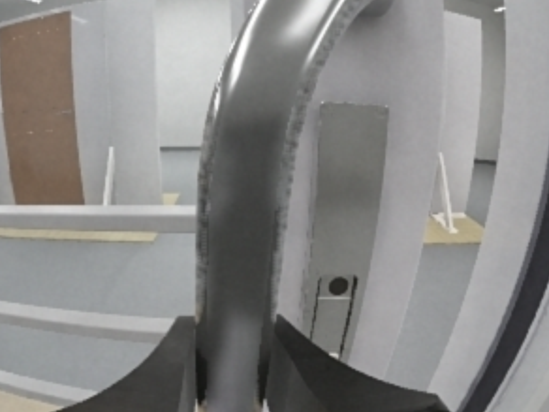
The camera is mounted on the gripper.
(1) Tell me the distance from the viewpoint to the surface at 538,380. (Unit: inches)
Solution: 7.3 in
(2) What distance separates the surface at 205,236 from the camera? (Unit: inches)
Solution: 3.0 in
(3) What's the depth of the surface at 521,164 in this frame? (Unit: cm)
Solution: 19.6 cm
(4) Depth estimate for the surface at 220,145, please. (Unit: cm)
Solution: 7.1 cm
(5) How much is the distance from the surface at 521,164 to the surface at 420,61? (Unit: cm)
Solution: 13.2 cm
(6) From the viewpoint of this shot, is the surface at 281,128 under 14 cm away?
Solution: yes
